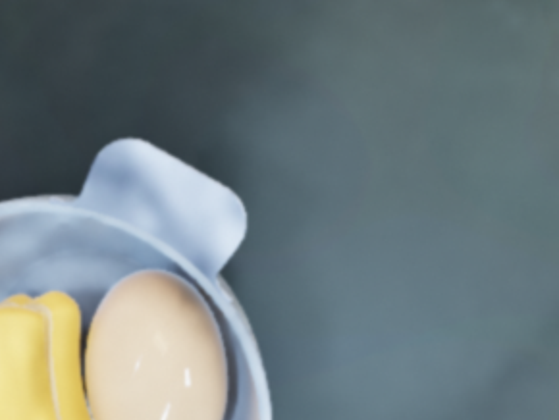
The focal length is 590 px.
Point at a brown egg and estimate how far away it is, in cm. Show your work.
Position in the image: (135, 326)
Edges: (85, 368), (227, 368)
Apparent size = 227 − 85 = 142 px
True size ≈ 4.0 cm
Distance from the camera = focal length × true size ÷ apparent size = 590 × 4.0 ÷ 142 = 16.6 cm
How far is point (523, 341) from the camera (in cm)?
19.9
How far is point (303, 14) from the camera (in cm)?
16.9
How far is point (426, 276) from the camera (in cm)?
19.2
